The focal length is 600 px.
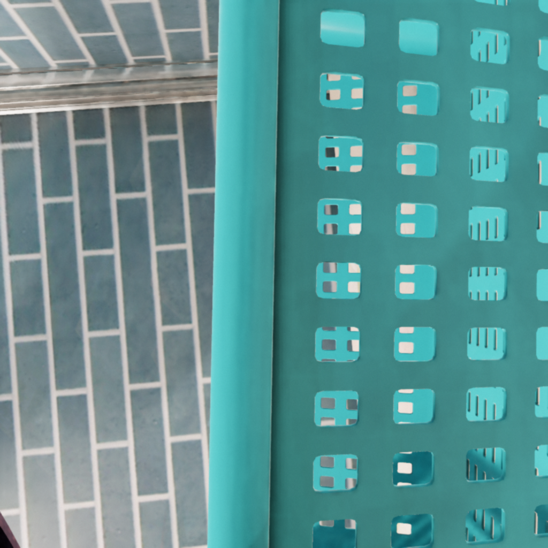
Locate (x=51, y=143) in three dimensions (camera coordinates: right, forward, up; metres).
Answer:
(-0.251, 0.674, 0.147)

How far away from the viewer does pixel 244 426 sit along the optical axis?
8.2cm

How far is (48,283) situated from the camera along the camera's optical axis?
0.667 m

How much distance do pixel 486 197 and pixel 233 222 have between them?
1.91 inches

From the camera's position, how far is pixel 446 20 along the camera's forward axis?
0.103 metres

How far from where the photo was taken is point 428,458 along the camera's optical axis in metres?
0.311

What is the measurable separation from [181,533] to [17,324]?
297 millimetres

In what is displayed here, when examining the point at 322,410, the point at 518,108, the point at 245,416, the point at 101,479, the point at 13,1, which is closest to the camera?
the point at 245,416

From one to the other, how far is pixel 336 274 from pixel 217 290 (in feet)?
0.799

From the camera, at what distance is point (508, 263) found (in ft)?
0.345

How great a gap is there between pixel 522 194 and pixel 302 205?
41 mm

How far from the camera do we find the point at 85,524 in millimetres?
661

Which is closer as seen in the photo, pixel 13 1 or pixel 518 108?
pixel 518 108

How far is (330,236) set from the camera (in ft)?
0.319

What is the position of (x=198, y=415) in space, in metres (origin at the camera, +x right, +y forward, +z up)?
(-0.085, 0.674, -0.159)

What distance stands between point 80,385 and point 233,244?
0.633 m

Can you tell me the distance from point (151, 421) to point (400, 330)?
1.122ft

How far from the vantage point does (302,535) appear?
9.5 centimetres

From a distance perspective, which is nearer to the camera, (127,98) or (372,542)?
(372,542)

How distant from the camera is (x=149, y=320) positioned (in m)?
0.673

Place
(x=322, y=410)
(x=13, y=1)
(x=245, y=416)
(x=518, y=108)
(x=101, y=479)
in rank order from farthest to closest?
(x=101, y=479) > (x=13, y=1) > (x=322, y=410) > (x=518, y=108) > (x=245, y=416)

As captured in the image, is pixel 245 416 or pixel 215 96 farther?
pixel 215 96

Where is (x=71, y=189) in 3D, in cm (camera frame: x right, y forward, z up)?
(-22.8, 67.4, 9.5)
